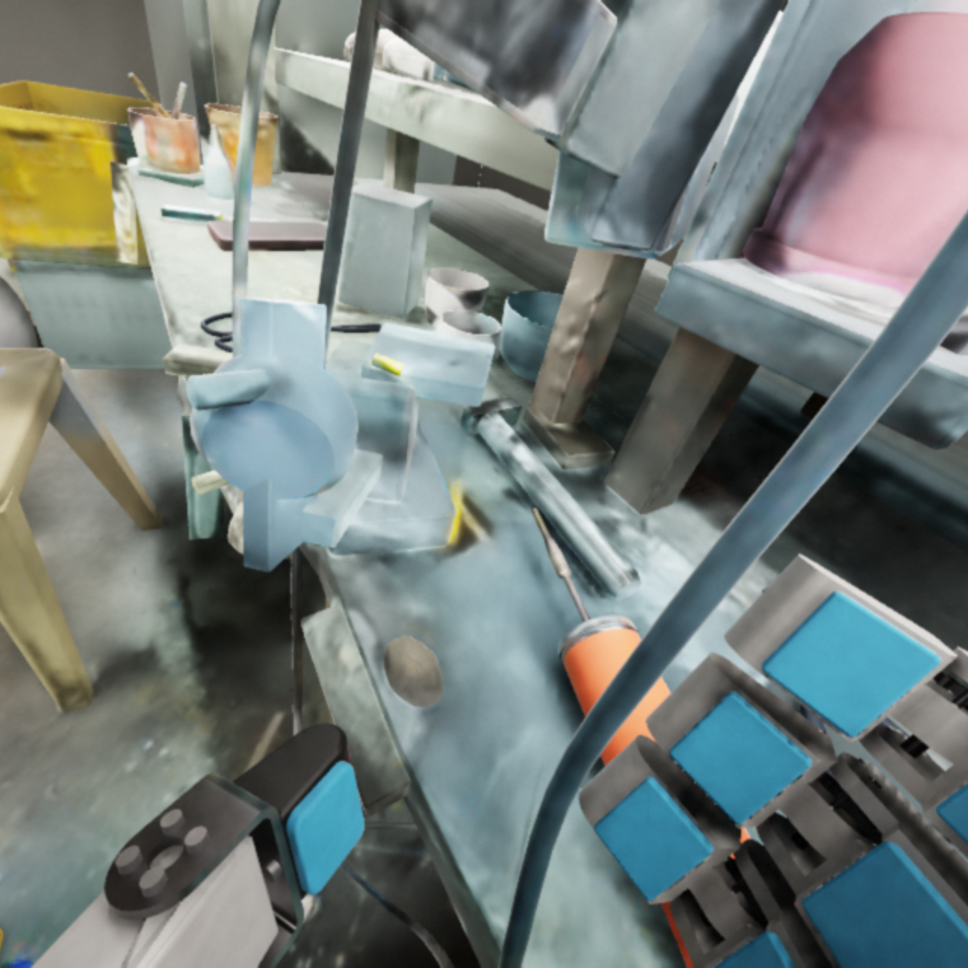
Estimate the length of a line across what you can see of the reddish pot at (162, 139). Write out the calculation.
Actual size ≈ 10.6 cm
Edge pixels: (130, 128), (193, 117)
Size in pixels = √((193 − 130)² + (128 − 117)²) = 64 px
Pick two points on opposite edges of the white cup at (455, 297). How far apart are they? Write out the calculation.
Actual size ≈ 6.3 cm
Edge pixels: (425, 297), (485, 297)
Size in pixels = 485 − 425 = 60 px
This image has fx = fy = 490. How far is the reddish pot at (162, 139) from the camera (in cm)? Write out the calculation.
Depth = focal length × actual size / size in pixels = 490 × 10.6 / 64 = 81.2 cm
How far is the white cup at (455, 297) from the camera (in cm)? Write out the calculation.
Depth = focal length × actual size / size in pixels = 490 × 6.3 / 60 = 51.5 cm
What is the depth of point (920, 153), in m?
0.154
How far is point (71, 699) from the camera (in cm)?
72.4
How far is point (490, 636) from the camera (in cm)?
25.0
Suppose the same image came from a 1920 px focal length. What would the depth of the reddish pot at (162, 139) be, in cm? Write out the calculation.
Depth = focal length × actual size / size in pixels = 1920 × 10.6 / 64 = 318.0 cm
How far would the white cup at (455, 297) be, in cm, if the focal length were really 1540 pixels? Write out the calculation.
Depth = focal length × actual size / size in pixels = 1540 × 6.3 / 60 = 161.7 cm
